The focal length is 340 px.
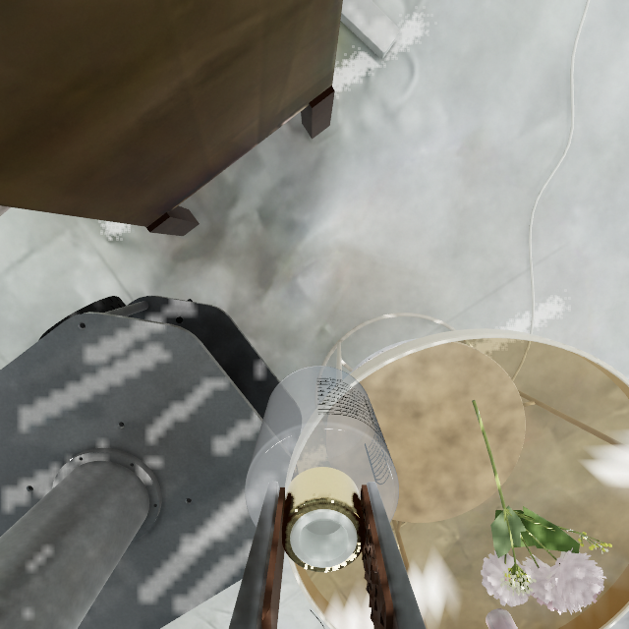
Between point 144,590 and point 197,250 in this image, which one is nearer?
point 144,590

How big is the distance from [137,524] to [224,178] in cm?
76.6

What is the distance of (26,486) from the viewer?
0.610m

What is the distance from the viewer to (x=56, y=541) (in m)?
0.437

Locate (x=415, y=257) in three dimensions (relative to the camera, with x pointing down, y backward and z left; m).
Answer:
(-0.152, -0.903, -0.271)

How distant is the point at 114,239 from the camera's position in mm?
888

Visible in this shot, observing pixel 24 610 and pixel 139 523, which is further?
pixel 139 523

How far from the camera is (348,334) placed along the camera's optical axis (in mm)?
931

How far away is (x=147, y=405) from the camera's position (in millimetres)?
582

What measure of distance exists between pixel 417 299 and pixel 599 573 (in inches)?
24.72

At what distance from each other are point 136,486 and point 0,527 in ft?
0.983

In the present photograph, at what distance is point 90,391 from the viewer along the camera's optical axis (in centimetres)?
57.6

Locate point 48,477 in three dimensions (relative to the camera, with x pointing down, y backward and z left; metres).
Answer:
(0.294, -0.607, 0.481)

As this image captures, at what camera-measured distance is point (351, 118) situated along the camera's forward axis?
0.838 metres

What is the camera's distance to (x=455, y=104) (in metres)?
0.834

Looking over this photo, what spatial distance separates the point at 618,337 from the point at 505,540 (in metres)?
0.800

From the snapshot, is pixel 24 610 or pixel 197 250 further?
pixel 197 250
